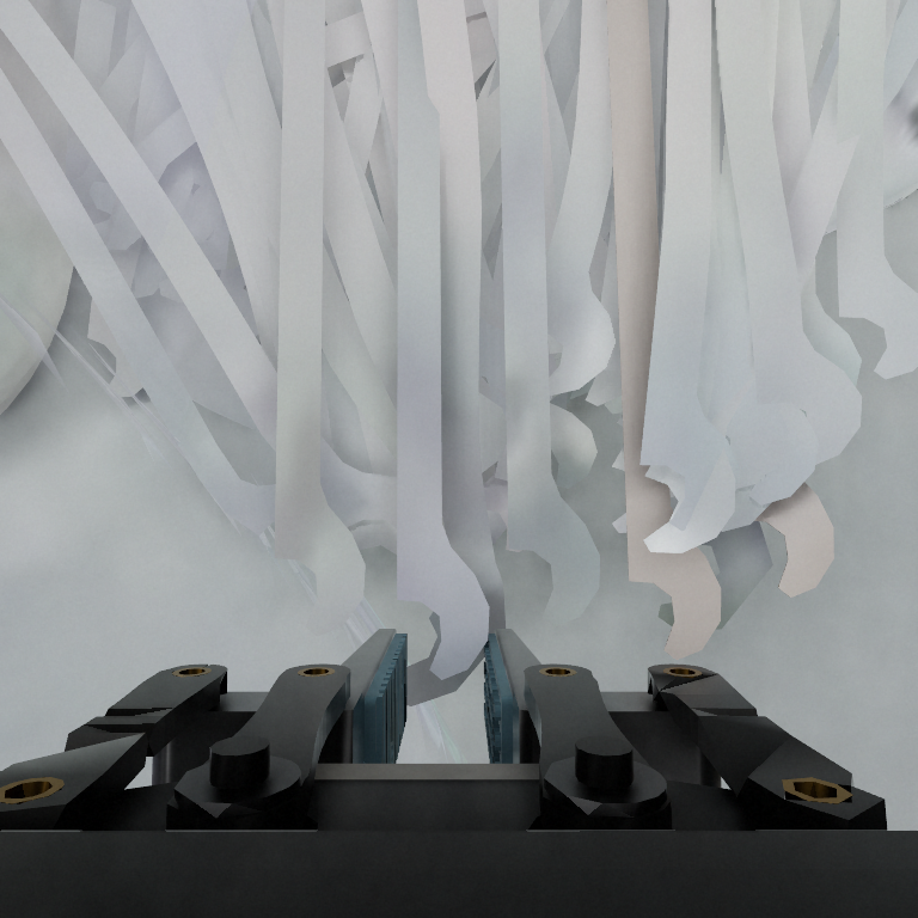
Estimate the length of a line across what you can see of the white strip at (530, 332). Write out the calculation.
Real size ≈ 15.8 cm
Edges: (498, 40), (562, 623)
Apparent size = √((562 - 498)² + (623 - 40)²) = 587 px
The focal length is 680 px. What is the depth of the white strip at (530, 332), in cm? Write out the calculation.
Distance = focal length · real size / apparent size = 680 · 15.8 / 587 = 18.3 cm
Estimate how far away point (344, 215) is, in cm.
18.8
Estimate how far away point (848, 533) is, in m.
0.256
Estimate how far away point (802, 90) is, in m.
0.185
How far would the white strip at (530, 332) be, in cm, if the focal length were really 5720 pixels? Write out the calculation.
Distance = focal length · real size / apparent size = 5720 · 15.8 / 587 = 154.0 cm
